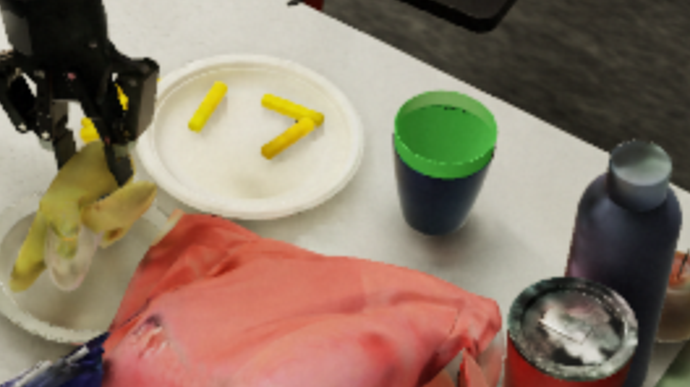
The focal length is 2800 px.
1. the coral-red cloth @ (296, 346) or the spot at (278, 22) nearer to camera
The coral-red cloth @ (296, 346)
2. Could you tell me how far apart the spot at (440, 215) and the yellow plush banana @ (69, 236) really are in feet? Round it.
1 ft
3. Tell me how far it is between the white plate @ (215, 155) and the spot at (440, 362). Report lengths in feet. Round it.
1 ft
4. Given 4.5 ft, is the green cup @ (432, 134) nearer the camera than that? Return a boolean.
False
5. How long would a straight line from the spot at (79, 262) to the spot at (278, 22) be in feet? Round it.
1 ft
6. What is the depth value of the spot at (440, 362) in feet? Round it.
6 ft
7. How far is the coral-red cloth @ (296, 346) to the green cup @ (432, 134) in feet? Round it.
1 ft
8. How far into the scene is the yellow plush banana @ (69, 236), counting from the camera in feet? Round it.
7 ft
